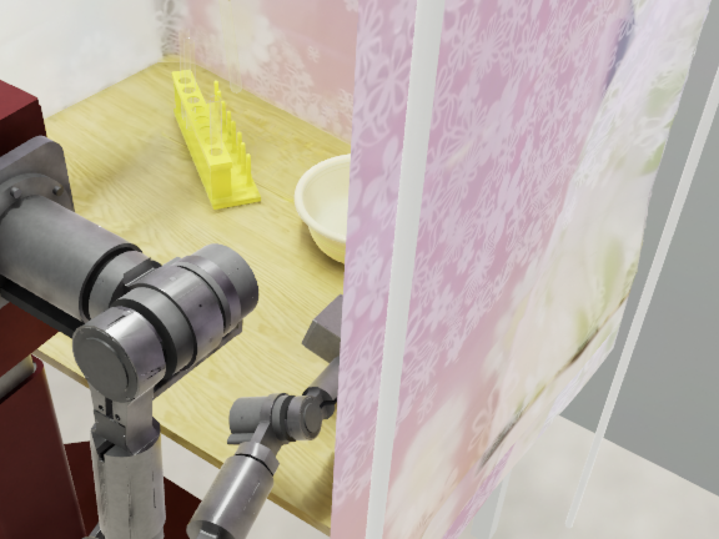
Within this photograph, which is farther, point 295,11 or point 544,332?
point 295,11

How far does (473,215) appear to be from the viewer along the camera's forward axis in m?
0.872

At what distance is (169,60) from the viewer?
195.1 centimetres

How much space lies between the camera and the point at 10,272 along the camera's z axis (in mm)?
887

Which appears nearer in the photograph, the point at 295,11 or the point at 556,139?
the point at 556,139

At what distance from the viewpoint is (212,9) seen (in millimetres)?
1841

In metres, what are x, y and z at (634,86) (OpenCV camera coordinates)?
(0.338, -0.225, 1.210)

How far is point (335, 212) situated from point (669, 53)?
61.0cm

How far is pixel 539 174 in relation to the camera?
3.381ft

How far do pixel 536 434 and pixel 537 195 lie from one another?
1.764ft

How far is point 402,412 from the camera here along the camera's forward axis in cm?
92.7

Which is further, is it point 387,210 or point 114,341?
point 114,341

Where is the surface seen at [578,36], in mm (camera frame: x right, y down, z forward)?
(212, -225, 952)

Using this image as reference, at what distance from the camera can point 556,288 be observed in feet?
4.339

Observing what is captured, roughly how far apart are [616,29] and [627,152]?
0.928 ft

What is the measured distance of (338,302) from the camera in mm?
1291

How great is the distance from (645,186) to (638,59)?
285 mm
